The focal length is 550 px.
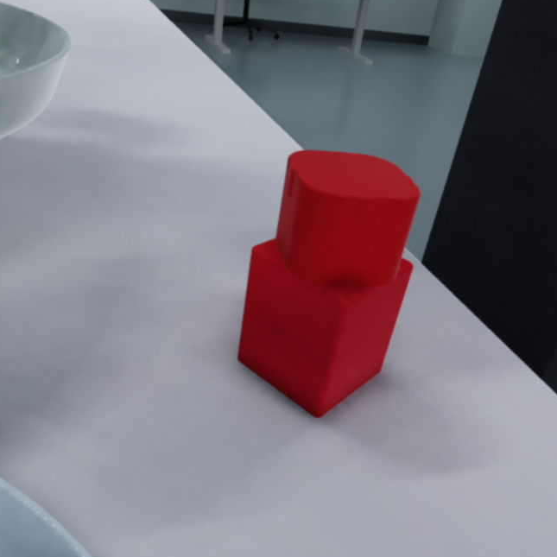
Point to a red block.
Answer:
(328, 295)

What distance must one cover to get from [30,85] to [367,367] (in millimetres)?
115

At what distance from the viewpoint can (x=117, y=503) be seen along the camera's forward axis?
11.4 centimetres

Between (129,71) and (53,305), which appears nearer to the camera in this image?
(53,305)

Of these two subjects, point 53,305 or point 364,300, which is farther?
point 53,305

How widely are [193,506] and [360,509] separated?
3.6 cm

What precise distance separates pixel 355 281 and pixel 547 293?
241 millimetres

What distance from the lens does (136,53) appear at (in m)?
0.489

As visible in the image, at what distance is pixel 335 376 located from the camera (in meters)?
0.137

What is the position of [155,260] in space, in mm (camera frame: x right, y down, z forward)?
(-44, -6, 198)

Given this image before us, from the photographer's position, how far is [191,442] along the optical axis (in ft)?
0.426

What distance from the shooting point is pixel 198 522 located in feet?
0.369

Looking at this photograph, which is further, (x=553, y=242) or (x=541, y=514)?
(x=553, y=242)

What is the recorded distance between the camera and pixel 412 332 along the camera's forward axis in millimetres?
182

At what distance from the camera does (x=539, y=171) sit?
1.067 feet

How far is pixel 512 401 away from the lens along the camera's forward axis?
0.523 ft

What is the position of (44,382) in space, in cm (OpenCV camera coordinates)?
(-5.9, 2.6, 14.0)

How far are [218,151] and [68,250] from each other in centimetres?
13.1
